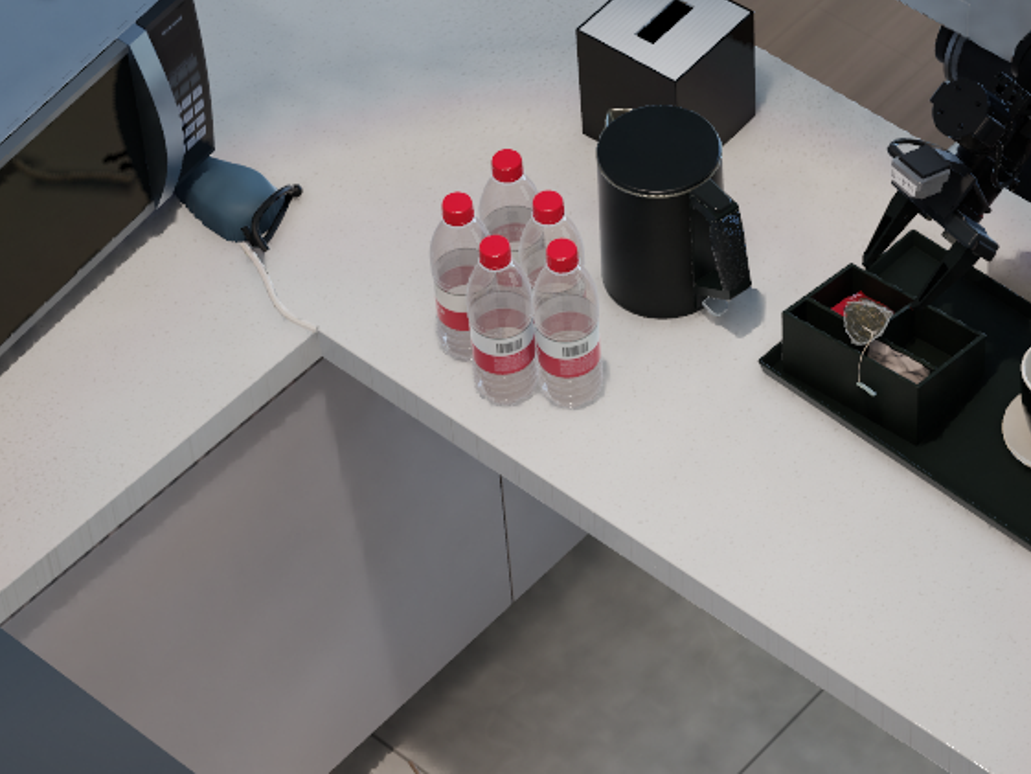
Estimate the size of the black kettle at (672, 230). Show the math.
True size: about 21.6 cm
Opposite edges: (663, 104), (679, 317)
Size in the image = sqrt((679 - 663)^2 + (317 - 104)^2) = 214 px
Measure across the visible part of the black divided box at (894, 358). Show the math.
True size: about 18.5 cm
Opposite edges: (795, 303), (961, 396)
Size in the image = sqrt((961 - 795)^2 + (396 - 303)^2) = 190 px
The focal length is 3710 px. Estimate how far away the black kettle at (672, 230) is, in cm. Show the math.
Distance from the camera = focal length * true size / size in the image = 3710 * 21.6 / 214 = 374.5 cm
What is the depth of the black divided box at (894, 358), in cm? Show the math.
Distance from the camera = focal length * true size / size in the image = 3710 * 18.5 / 190 = 361.2 cm
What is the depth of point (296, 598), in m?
3.913
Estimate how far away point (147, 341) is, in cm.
366.9
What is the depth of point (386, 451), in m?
3.925
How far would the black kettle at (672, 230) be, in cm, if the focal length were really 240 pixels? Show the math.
Distance from the camera = focal length * true size / size in the image = 240 * 21.6 / 214 = 24.2 cm
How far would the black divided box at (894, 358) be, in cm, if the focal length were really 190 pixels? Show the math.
Distance from the camera = focal length * true size / size in the image = 190 * 18.5 / 190 = 18.5 cm
